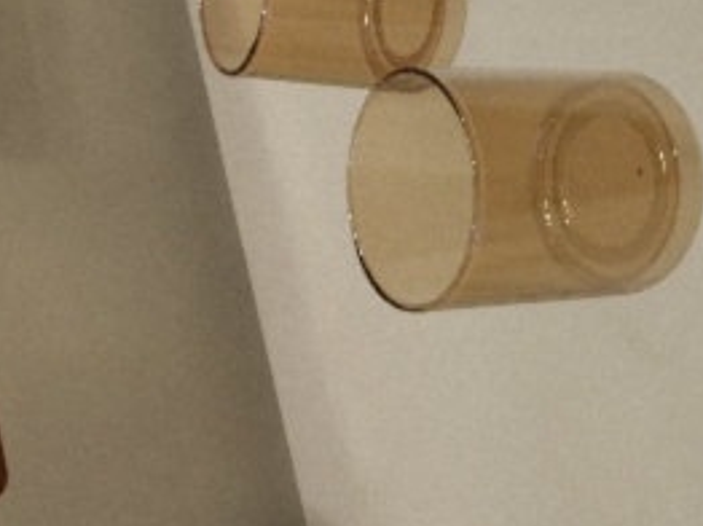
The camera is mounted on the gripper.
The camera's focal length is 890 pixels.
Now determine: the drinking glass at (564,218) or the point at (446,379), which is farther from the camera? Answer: The point at (446,379)
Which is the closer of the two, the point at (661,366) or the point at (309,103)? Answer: The point at (661,366)
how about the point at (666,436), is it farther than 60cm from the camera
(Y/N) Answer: N
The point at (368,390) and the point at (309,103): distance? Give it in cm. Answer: Approximately 16.2cm
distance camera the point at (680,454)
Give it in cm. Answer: Approximately 28.8cm
